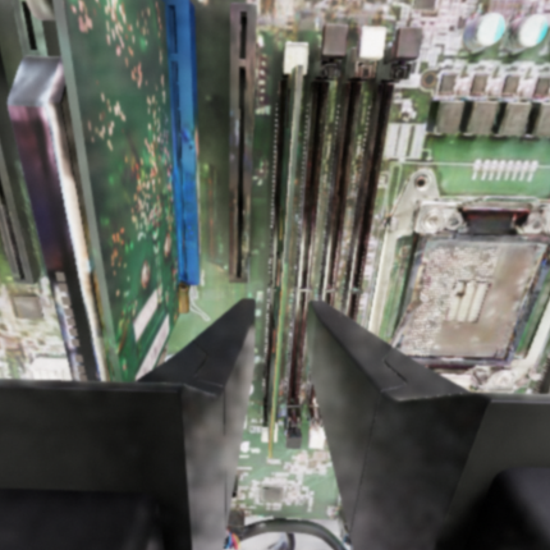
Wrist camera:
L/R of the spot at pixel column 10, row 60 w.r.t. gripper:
left
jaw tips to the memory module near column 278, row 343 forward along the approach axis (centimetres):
0.8
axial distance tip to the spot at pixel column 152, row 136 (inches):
0.4
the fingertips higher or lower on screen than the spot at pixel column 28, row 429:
higher
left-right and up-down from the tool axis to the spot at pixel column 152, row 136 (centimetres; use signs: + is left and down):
(+3.5, -4.9)
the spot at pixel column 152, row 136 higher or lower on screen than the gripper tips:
higher
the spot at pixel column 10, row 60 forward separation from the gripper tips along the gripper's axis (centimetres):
4.1
